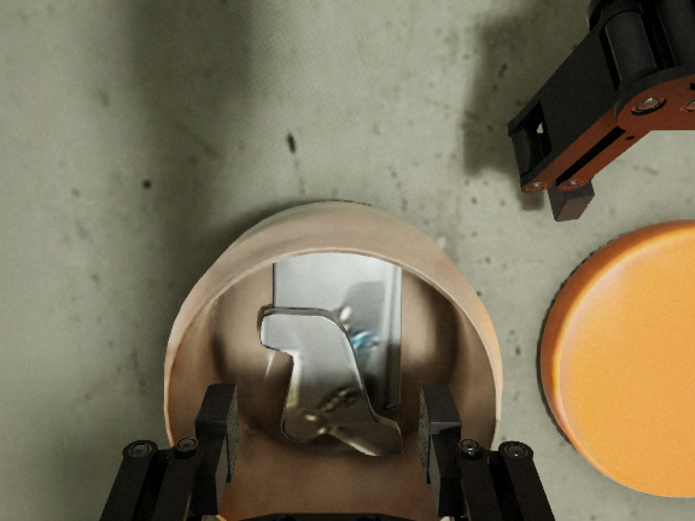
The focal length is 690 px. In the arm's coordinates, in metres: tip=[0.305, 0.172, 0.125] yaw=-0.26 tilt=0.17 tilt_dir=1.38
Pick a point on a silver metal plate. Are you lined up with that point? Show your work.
Silver metal plate: at (357, 347)
Spot straight below the gripper: (330, 372)
Gap right in the picture ≈ 0.009 m
Gap up in the picture ≈ 0.005 m
Picture right, in the arm's axes = (cos(yaw), sin(yaw)) = (cos(-0.26), sin(-0.26)) = (0.966, -0.257)
Picture up, in the arm's axes = (-sin(yaw), cos(yaw)) = (0.257, 0.966)
Move = gap right · picture right + gap up · picture up = 0.009 · (0.966, -0.257) + 0.005 · (0.257, 0.966) = (0.010, 0.003) m
Goal = tip + move = (0.305, 0.172) + (0.010, 0.003) = (0.315, 0.175) m
Distance to move = √(0.010² + 0.003²) = 0.010 m
Lined up (within 0.02 m)? 0.010 < 0.02, so yes
